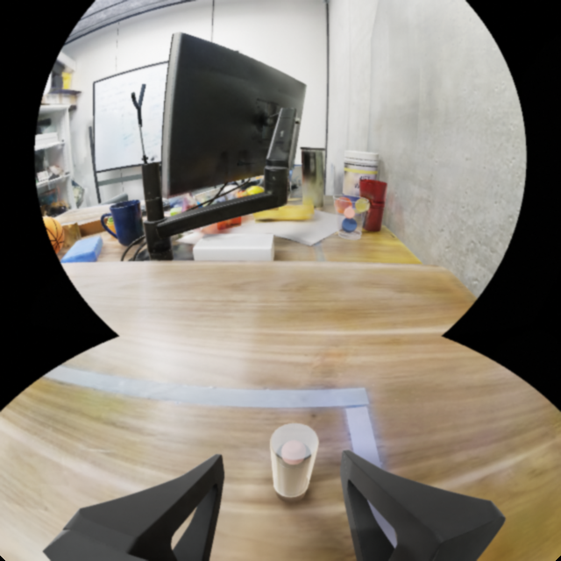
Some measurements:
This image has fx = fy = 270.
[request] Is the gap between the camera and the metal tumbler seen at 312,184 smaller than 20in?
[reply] No.
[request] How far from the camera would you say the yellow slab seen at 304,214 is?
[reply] The depth is 78.0cm.
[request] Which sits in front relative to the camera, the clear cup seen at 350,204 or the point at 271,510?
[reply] The point at 271,510 sits closer.
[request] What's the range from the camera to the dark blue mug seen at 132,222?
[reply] 57.6cm or so.
